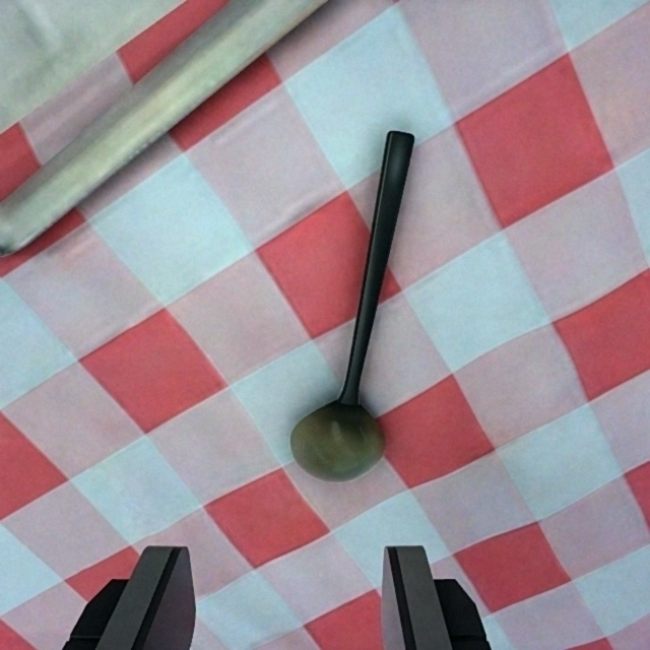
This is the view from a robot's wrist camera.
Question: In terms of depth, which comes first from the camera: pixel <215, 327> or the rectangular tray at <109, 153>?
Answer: The rectangular tray at <109, 153>

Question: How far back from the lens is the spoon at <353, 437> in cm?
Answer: 17.8 cm

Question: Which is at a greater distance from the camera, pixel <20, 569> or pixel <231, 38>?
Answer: Pixel <20, 569>

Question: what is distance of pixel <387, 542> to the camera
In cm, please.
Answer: 21.5 cm

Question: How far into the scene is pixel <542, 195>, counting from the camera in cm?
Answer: 16.5 cm

